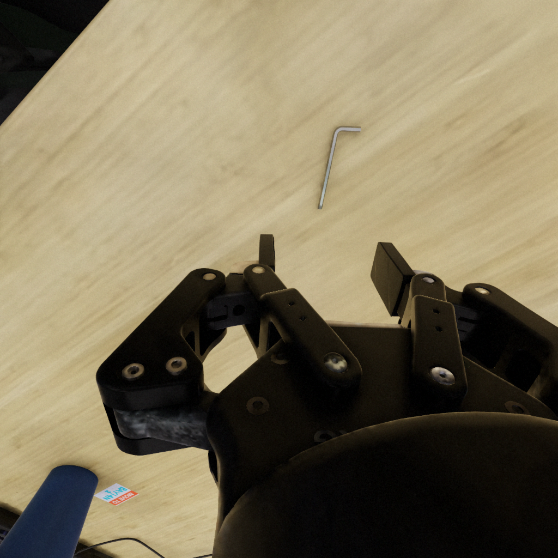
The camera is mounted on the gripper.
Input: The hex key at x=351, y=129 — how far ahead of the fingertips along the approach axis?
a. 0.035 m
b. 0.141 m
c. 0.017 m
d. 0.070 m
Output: d
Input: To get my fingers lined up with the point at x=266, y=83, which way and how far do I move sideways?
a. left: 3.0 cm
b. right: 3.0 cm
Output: a
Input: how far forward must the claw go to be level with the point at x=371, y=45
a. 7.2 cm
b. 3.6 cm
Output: a
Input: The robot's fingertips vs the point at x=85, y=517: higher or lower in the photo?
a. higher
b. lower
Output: a
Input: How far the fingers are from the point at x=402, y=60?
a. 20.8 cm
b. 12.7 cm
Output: b
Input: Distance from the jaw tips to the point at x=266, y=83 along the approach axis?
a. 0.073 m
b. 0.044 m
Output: a
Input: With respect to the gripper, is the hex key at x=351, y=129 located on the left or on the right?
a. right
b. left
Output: a
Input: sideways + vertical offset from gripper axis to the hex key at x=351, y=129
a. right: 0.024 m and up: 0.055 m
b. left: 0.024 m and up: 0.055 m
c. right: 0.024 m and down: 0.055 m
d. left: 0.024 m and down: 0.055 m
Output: a
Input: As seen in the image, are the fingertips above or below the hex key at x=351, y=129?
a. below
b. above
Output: a
